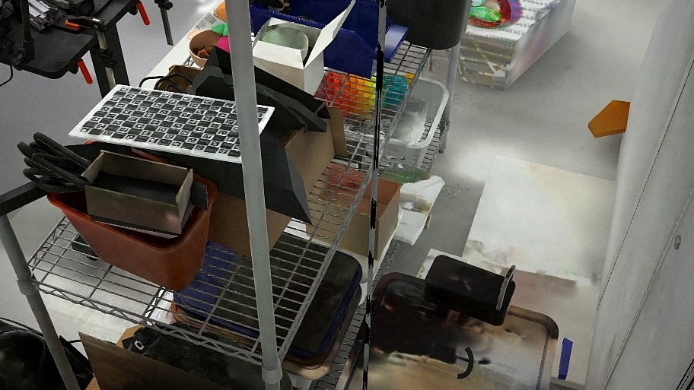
camera depth of point (x=240, y=7) = 3.0 ft
depth order the orange basket at (x=125, y=225) vs point (x=575, y=42) - farther = point (x=575, y=42)
farthest of point (x=618, y=363) and the checkerboard calibration board at (x=151, y=128) = point (x=618, y=363)
point (x=70, y=271) camera depth = 8.2 ft
